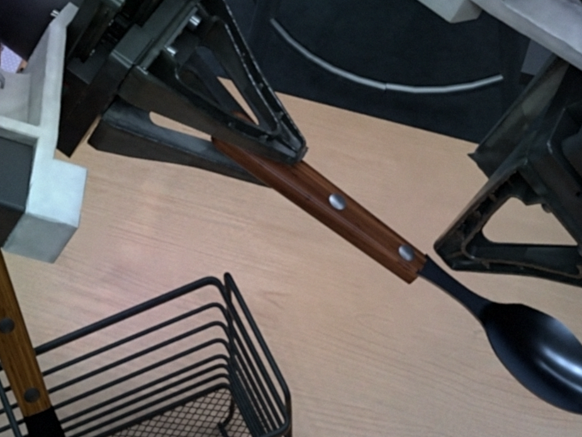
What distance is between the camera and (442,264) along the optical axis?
0.88 metres

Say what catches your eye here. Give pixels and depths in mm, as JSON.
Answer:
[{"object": "black wire basket", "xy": [234, 381], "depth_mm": 789}, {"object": "utensil", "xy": [569, 374], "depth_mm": 682}]

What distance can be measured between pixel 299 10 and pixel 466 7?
123.4 centimetres

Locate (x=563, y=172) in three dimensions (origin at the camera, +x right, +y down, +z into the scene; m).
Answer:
(0.090, -0.015, 0.553)

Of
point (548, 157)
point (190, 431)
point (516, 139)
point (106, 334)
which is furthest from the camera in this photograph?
point (106, 334)

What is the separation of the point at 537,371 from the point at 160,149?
17.6cm

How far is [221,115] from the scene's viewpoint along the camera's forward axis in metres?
0.65

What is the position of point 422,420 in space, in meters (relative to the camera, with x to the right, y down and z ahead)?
(0.066, 0.100, 0.836)

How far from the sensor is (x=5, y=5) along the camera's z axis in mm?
637

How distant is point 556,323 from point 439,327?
180 mm

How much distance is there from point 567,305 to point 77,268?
0.844 feet

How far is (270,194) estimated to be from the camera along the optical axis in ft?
2.97

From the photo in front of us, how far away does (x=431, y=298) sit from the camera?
0.87 m

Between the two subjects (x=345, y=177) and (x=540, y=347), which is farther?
(x=345, y=177)

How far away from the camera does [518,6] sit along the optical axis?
554 mm

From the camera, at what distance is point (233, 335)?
2.425 feet

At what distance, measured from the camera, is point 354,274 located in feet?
2.88
